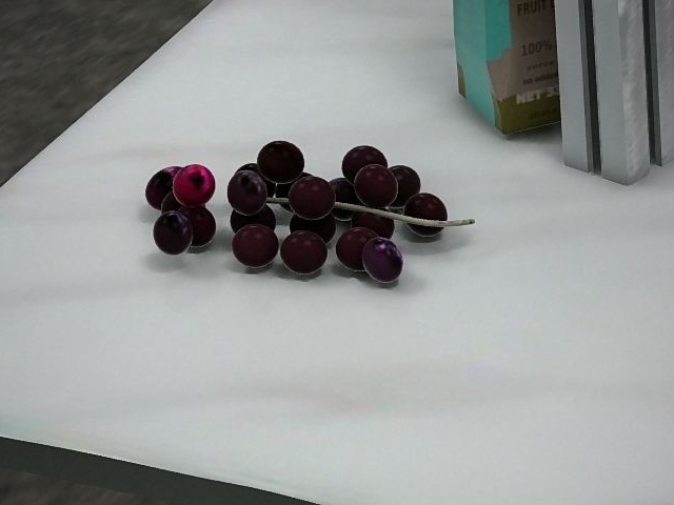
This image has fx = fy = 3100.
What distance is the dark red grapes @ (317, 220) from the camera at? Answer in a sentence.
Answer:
The depth is 1.4 metres.
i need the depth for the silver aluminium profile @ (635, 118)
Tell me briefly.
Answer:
Depth: 1.4 metres.
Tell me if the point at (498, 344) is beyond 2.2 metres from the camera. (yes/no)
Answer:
No
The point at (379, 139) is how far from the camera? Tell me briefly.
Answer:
1.5 metres, roughly.
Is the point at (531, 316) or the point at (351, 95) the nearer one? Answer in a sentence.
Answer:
The nearer one is the point at (531, 316).
